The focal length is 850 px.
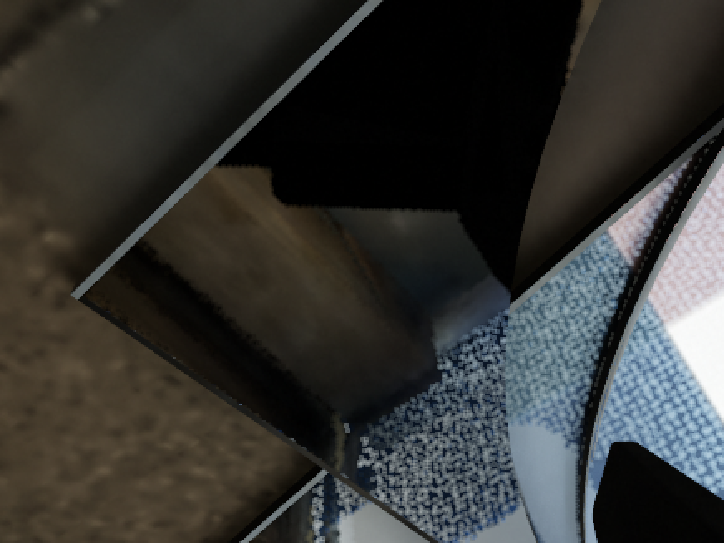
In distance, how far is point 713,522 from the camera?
3.54 inches

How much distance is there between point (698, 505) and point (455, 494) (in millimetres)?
65

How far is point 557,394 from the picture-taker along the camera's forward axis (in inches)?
5.77

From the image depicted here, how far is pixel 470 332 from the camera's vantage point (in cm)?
13.4

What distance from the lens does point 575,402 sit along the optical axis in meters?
0.148

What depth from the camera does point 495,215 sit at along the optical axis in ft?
0.401

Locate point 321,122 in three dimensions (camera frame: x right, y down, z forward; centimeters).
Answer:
(-0.5, -2.0, 11.2)

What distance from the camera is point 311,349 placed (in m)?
0.134

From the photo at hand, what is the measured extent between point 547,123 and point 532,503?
0.262 feet

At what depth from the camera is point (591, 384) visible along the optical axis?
0.146 meters

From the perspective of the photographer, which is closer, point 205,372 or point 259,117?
point 259,117

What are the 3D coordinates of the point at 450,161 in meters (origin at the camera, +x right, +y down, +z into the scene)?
(0.012, -0.015, 0.117)

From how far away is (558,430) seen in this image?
0.152 metres

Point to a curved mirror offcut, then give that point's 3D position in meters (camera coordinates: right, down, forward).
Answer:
[372, 249], at (0.002, -0.003, 0.124)

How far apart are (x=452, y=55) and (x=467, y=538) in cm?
9.4

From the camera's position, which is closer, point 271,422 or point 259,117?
point 259,117

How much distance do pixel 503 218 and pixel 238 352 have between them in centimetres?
4.6
